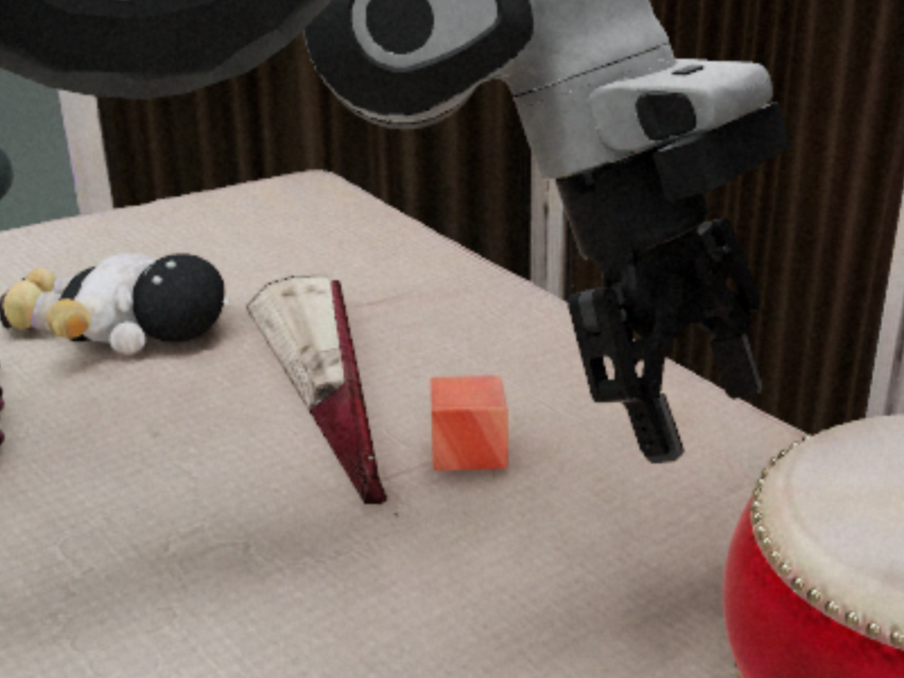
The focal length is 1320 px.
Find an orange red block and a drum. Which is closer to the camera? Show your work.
Orange red block: at (477, 426), depth ≈ 91.2 cm
Drum: at (875, 665), depth ≈ 61.9 cm
Depths: 61.9 < 91.2
Closer to the camera: drum
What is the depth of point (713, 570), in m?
0.842
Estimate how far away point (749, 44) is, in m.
1.269
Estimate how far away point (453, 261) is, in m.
1.238
